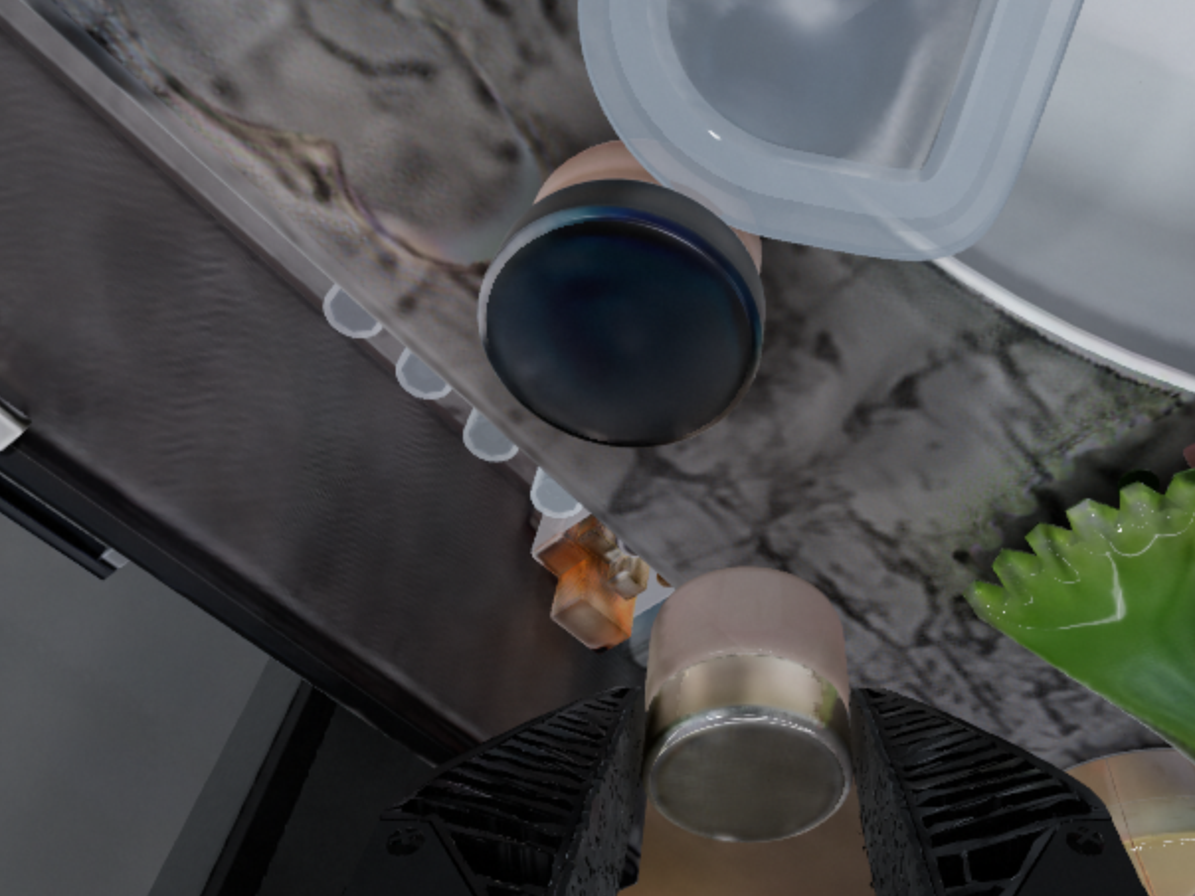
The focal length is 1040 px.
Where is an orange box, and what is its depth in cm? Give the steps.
Pixel: (606, 616)
Endpoints: (563, 573), (628, 638)
Apparent size = √((628 − 563)² + (638 − 573)²) = 92 px
Actual size ≈ 6.0 cm
Distance from the camera = focal length × actual size / apparent size = 1040 × 6.0 / 92 = 67.8 cm
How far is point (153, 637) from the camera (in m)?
1.248
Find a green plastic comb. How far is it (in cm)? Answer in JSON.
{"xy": [1126, 594], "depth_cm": 21.9}
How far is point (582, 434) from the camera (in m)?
0.180
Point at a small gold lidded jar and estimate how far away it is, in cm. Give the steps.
Pixel: (770, 624)
Endpoints: (651, 637), (844, 639)
Apparent size = √((844 − 651)² + (639 − 637)²) = 193 px
Actual size ≈ 3.4 cm
Distance from the camera = focal length × actual size / apparent size = 1040 × 3.4 / 193 = 18.3 cm
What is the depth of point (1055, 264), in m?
0.237
